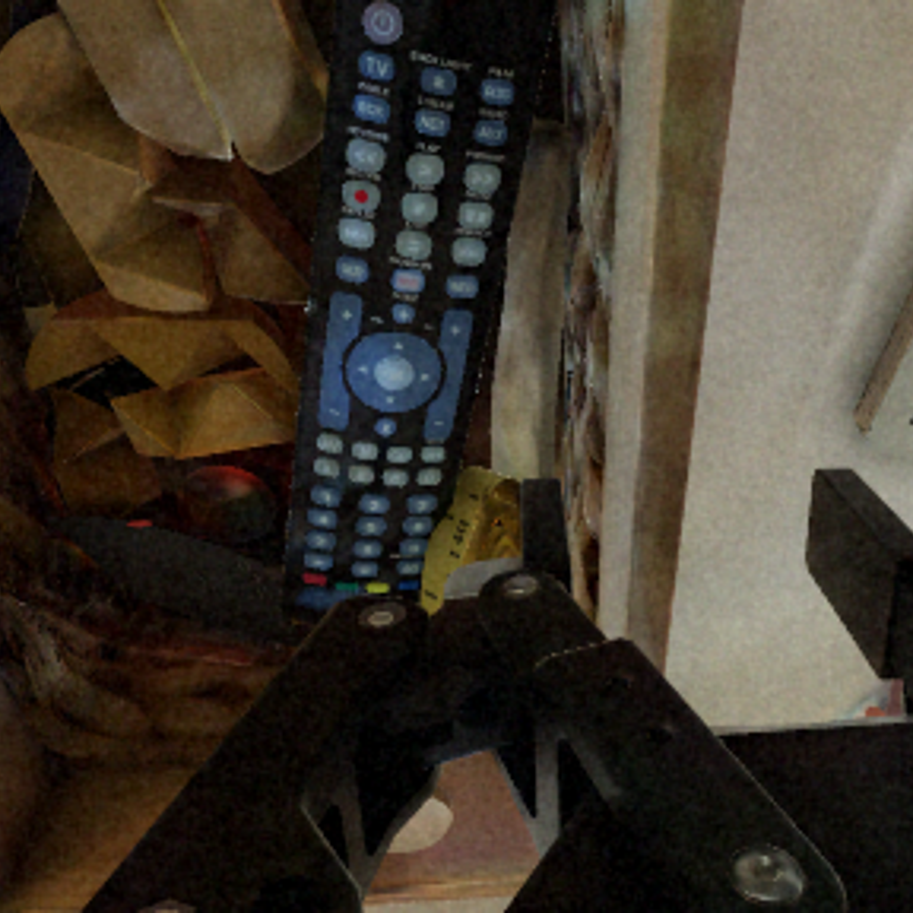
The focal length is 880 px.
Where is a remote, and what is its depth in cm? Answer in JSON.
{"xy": [420, 115], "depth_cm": 20.4}
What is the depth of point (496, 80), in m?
0.203
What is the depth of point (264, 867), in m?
0.076
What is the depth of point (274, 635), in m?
0.312
